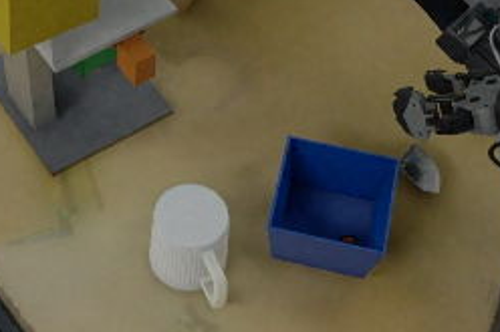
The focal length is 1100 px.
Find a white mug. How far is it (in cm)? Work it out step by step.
Location: (204, 226)
Edges: (187, 289), (191, 185)
Apparent span = √((191 − 187)² + (289 − 185)²) = 104 px
Physical span ≈ 12.1 cm
Distance from the camera = focal length × physical span ÷ apparent span = 1100 × 12.1 ÷ 104 = 128.0 cm
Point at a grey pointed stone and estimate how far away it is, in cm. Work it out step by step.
Location: (420, 163)
Edges: (405, 152), (439, 187)
Apparent span = √((439 − 405)² + (187 − 152)²) = 49 px
Physical span ≈ 6.1 cm
Distance from the camera = focal length × physical span ÷ apparent span = 1100 × 6.1 ÷ 49 = 136.9 cm
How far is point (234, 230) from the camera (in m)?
1.31
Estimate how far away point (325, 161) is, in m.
1.30
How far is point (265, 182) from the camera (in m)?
1.35
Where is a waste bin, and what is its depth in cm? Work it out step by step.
Location: (333, 198)
Edges: (320, 269), (346, 147)
Apparent span = √((346 − 320)² + (269 − 147)²) = 125 px
Physical span ≈ 14.4 cm
Distance from the camera = focal length × physical span ÷ apparent span = 1100 × 14.4 ÷ 125 = 126.7 cm
